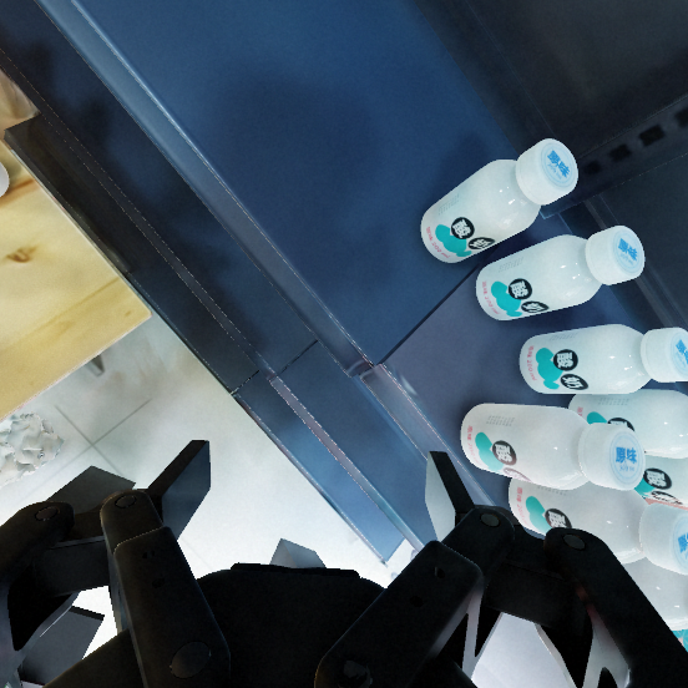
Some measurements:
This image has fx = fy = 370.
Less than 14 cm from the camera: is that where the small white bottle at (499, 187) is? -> Nope
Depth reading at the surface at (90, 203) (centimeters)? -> ~96.0 cm
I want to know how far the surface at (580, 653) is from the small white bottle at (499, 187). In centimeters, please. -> ~26.1 cm
